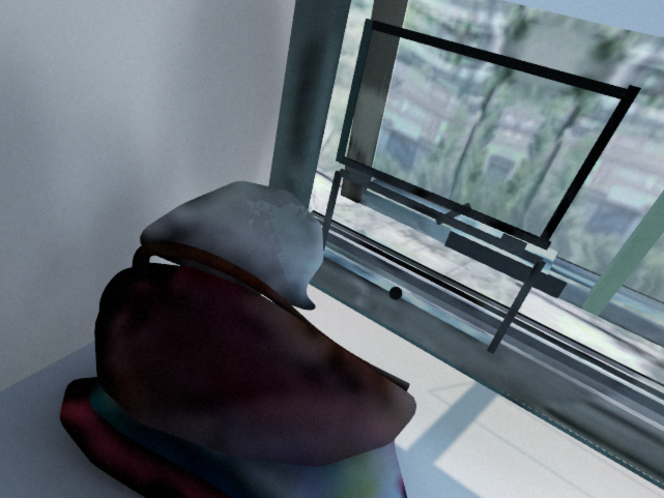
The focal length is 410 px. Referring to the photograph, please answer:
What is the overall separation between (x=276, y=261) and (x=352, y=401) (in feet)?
0.433

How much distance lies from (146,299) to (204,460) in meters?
0.129

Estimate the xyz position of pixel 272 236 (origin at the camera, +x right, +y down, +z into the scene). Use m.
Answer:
(-0.052, -0.011, 0.356)

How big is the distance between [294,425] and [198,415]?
7.0 cm

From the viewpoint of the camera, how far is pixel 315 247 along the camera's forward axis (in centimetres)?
37.0

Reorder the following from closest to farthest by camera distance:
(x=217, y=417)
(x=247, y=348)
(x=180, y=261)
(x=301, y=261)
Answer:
1. (x=217, y=417)
2. (x=247, y=348)
3. (x=180, y=261)
4. (x=301, y=261)

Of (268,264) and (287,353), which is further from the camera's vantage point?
(268,264)

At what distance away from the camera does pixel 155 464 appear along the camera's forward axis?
1.029 feet

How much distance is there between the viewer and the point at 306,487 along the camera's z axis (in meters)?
0.309

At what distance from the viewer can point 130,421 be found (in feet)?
1.041

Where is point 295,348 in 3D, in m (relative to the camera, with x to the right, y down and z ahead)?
(-0.029, 0.079, 0.328)

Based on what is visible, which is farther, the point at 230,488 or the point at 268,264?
the point at 268,264

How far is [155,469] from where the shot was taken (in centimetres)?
31.2

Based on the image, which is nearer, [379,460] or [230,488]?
[230,488]

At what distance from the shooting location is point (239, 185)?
349 mm

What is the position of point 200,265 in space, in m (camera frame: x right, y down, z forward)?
(-0.111, 0.014, 0.345)

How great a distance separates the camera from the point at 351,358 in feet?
1.105

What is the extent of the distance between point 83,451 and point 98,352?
0.080 m

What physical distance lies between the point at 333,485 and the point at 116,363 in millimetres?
184

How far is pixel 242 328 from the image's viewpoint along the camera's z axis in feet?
1.064

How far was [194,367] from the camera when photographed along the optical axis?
308 mm

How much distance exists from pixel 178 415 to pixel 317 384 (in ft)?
0.337

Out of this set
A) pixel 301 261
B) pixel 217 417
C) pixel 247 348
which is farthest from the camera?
pixel 301 261
